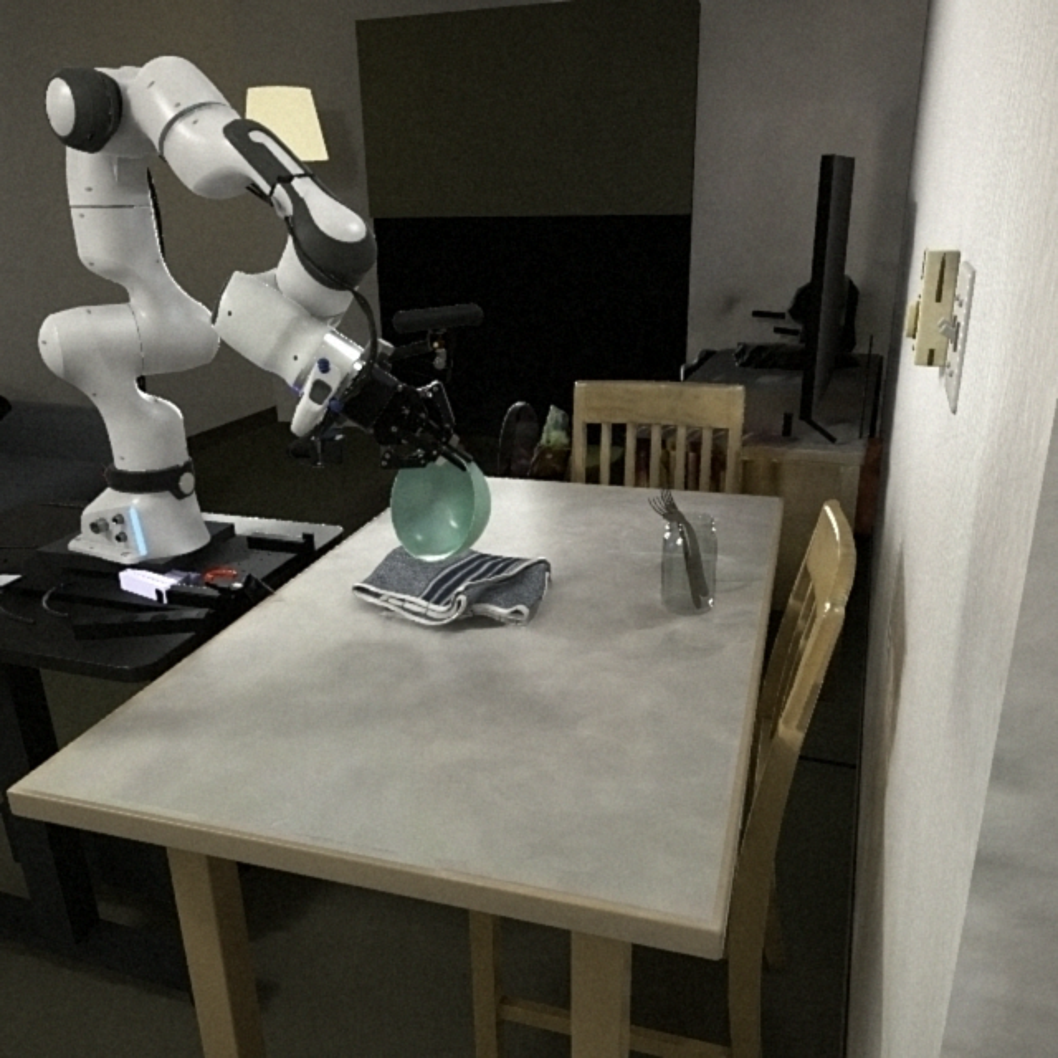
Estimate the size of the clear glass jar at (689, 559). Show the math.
True size: about 15.4 cm
Edges: (689, 511), (689, 616)
Size in the image = 616 - 511 = 105 px
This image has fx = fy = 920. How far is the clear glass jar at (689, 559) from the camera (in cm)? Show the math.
Distance = focal length * true size / size in the image = 920 * 15.4 / 105 = 134.9 cm
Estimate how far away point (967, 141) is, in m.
0.957
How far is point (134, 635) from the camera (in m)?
1.334
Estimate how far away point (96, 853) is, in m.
1.733
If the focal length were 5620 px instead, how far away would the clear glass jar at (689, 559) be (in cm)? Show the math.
Distance = focal length * true size / size in the image = 5620 * 15.4 / 105 = 824.3 cm
